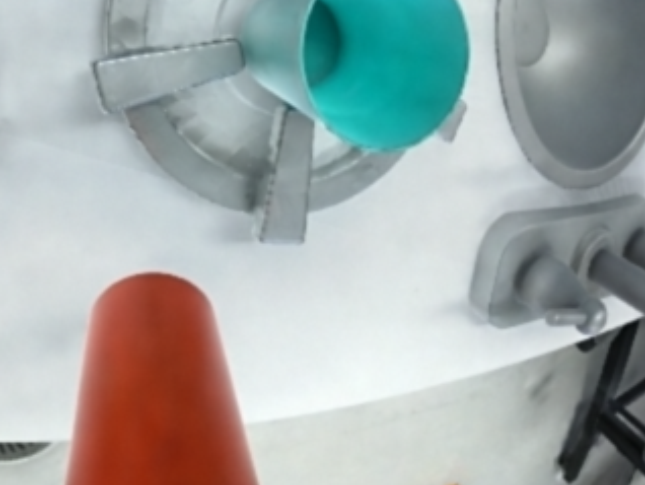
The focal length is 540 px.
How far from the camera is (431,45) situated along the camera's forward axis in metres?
0.141

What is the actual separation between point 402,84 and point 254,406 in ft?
0.545

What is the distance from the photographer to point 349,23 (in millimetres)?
173

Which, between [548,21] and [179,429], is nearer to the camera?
[179,429]

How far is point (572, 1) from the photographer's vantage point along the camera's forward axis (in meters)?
0.307

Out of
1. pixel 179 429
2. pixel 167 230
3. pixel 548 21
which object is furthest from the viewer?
pixel 548 21

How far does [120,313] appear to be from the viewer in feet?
0.374

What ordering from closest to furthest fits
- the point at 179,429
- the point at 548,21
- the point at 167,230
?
the point at 179,429 < the point at 167,230 < the point at 548,21

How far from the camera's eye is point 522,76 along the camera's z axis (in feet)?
1.042

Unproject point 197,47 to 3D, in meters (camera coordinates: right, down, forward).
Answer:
(-0.036, -0.059, 0.154)

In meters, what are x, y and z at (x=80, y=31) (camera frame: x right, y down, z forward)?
(-0.079, -0.071, 0.158)

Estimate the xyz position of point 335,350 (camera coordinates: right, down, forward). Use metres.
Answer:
(0.008, 0.050, 0.255)

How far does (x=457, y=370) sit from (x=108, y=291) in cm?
22.5

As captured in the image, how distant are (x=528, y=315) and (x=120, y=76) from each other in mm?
238

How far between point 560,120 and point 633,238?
84mm

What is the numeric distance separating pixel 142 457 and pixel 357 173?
0.152m

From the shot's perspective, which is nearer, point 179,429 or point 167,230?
point 179,429

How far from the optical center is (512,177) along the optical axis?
26.1cm

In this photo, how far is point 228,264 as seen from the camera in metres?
0.214

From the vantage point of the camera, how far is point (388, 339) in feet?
0.874

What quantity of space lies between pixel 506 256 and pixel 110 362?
20.6 cm

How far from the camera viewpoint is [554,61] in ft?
1.062
